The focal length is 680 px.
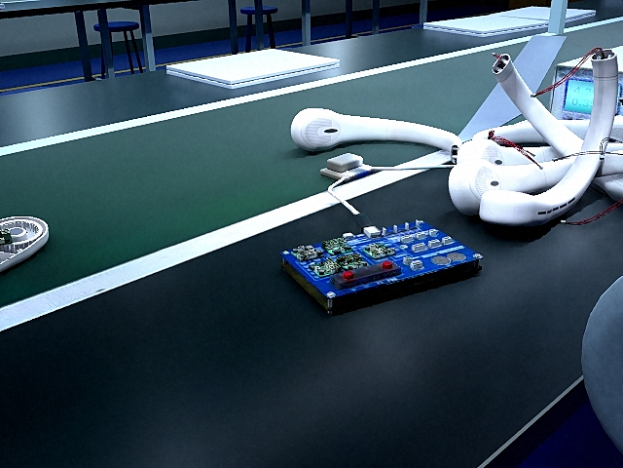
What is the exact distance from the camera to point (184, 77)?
1.516 metres

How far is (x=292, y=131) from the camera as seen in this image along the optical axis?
98.4 centimetres

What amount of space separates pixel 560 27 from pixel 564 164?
1.397 metres

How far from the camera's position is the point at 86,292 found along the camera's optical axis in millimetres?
626

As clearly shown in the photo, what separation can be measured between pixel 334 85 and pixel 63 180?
0.689 metres

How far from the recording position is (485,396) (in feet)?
1.574

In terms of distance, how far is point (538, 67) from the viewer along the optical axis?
5.108 feet

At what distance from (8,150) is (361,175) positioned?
54.7 centimetres

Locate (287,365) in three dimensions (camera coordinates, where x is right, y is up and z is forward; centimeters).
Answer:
(-1.8, -9.9, 51.8)

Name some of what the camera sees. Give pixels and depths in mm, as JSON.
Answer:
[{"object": "white curved neckband", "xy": [525, 213], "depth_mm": 694}, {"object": "blue test circuit board", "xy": [421, 246], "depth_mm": 655}, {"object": "small stacked box", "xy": [350, 166], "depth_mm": 901}]

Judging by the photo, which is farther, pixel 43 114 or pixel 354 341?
pixel 43 114

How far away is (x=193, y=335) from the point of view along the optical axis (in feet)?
1.826

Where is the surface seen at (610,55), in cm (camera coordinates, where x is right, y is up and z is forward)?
(33.8, 20.2, 77.0)

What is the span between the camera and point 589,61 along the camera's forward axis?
1022 millimetres

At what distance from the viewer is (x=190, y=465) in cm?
42.2

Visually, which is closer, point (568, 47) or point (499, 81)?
point (499, 81)

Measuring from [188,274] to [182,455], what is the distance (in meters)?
0.250

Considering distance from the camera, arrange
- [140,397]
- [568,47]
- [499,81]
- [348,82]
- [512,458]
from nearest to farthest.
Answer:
[512,458]
[140,397]
[499,81]
[348,82]
[568,47]
